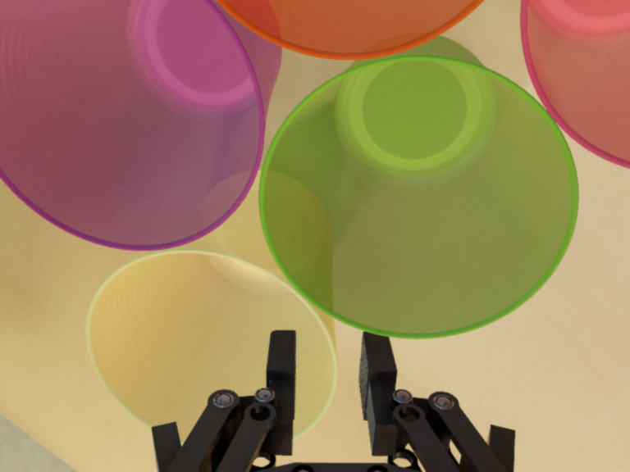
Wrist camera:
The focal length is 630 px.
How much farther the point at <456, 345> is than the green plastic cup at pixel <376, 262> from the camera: 7.5 cm.
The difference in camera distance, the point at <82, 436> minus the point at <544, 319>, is 7.4 cm.
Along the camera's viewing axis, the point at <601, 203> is 22.6 cm out.
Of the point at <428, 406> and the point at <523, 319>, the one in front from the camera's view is the point at <428, 406>.
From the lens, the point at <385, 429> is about 15.4 cm away.
